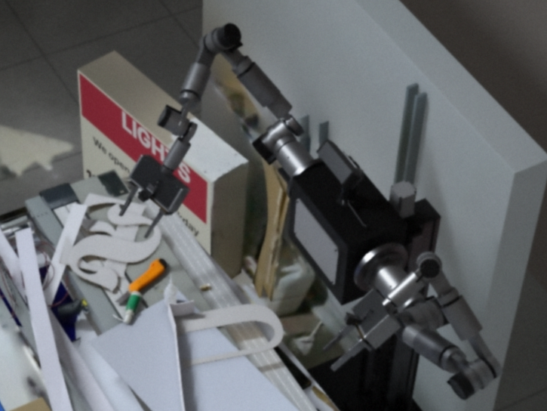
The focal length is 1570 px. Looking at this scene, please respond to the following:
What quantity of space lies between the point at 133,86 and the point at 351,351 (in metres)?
2.25

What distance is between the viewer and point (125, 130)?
5.61 metres

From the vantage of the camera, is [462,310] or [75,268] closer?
[462,310]

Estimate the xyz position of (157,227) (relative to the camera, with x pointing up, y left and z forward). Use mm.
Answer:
(-62, 336, 4543)

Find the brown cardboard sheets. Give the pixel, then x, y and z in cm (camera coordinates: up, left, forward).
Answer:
[278,190], at (5.3, -1.5, 534.7)

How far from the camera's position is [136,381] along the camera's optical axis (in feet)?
13.61

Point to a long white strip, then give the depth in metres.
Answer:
(53, 363), 4.155 metres

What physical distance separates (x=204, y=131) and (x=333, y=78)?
61.3 centimetres

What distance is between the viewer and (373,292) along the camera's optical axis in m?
3.70

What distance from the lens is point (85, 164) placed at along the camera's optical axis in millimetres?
6003

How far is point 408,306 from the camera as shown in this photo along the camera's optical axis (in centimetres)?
396.4

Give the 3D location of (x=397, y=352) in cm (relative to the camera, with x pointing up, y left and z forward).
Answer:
(-43.1, -36.5, 462.3)

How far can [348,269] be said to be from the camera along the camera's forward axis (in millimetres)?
4067

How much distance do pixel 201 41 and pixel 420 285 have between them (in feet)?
3.53

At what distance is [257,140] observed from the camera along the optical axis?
14.395 ft

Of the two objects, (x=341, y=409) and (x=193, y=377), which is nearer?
(x=193, y=377)

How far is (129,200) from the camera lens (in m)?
4.30

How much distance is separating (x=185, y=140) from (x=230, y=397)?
2.276ft

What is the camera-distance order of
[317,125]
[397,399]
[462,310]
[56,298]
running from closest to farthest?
[462,310], [56,298], [397,399], [317,125]
